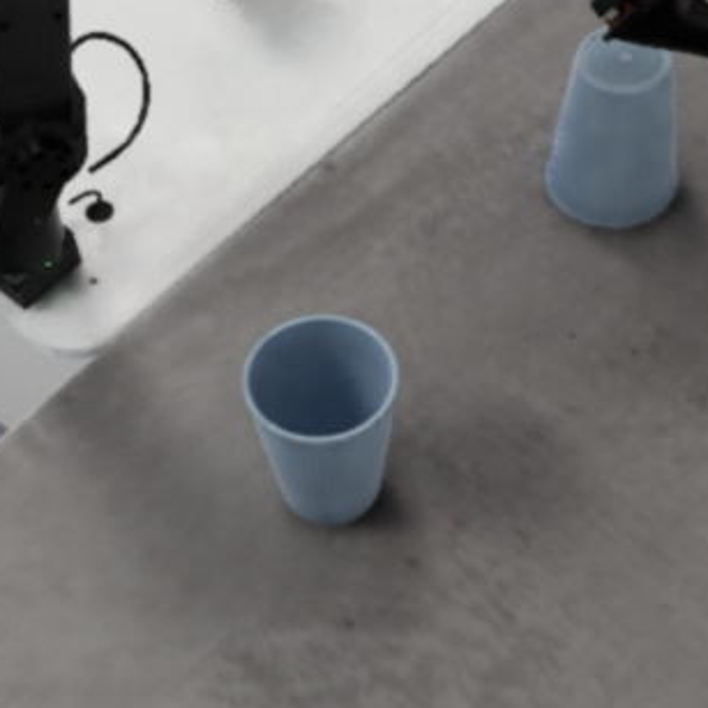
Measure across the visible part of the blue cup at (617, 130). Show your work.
Physical size ≈ 7.3 cm
Edges: (560, 117), (675, 145)
Size in the image = sqrt((675 - 560)^2 + (145 - 117)^2) = 118 px
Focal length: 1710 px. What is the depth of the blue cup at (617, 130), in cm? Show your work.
Distance = focal length * physical size / size in the image = 1710 * 7.3 / 118 = 105.8 cm
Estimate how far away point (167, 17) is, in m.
1.231
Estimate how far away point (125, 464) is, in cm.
102.8
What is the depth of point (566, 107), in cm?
105.6
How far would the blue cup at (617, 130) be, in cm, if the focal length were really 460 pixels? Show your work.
Distance = focal length * physical size / size in the image = 460 * 7.3 / 118 = 28.5 cm
